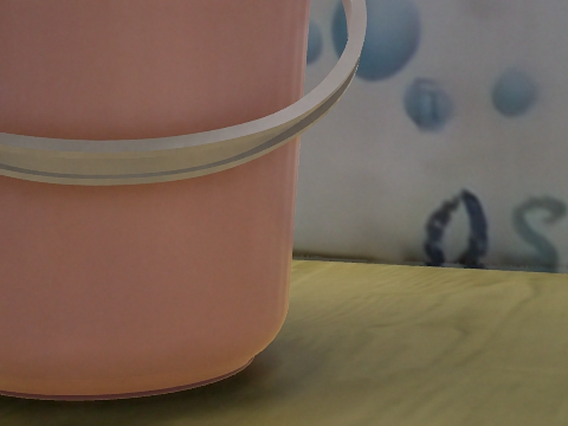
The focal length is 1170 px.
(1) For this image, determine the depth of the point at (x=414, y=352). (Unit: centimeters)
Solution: 52.6 centimetres
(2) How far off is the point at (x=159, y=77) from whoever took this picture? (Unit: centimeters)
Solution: 42.0 centimetres
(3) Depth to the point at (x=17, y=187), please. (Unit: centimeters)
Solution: 42.2 centimetres
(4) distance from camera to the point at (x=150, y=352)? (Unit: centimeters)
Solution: 43.9 centimetres
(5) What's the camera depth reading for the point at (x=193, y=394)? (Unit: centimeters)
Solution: 46.1 centimetres
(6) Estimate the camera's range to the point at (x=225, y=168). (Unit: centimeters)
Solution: 43.0 centimetres
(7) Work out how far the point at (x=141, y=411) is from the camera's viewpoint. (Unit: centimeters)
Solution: 43.9 centimetres
